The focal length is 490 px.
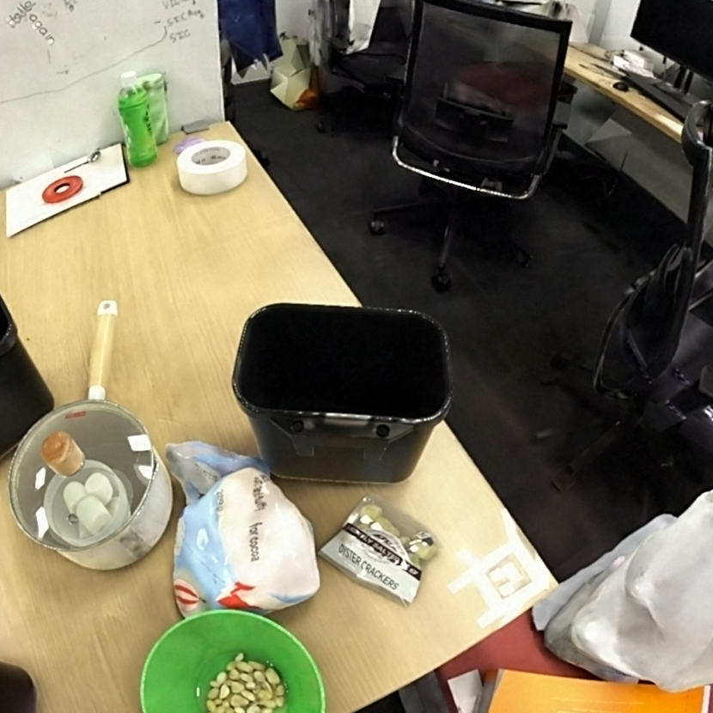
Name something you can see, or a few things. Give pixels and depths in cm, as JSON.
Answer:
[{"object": "glass lid", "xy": [70, 449], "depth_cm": 38.9}, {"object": "white bag", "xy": [679, 568], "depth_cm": 44.4}, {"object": "green bottle", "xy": [129, 99], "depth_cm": 80.2}]

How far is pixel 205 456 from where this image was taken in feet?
1.472

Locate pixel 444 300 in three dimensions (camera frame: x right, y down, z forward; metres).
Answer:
(0.329, -0.211, 1.800)

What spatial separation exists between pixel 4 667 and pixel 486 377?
4.911 feet

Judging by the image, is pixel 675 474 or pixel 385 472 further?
pixel 675 474

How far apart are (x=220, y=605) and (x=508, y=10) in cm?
143.9

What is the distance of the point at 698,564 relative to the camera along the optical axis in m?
0.435

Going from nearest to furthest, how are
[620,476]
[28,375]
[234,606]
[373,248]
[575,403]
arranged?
[234,606] → [28,375] → [620,476] → [575,403] → [373,248]

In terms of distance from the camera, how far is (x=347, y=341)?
19.74 inches

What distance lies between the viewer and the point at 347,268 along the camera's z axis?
1.876 metres

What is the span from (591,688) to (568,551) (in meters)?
0.771

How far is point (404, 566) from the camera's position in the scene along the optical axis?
45.8 cm

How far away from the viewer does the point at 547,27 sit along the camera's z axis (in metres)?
1.065

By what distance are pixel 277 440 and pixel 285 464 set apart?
54 mm

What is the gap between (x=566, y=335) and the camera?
1729 millimetres

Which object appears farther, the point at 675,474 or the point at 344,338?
the point at 675,474

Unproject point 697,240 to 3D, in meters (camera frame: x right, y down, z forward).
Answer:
(0.647, -0.221, 0.755)

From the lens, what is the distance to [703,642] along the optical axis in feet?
1.363
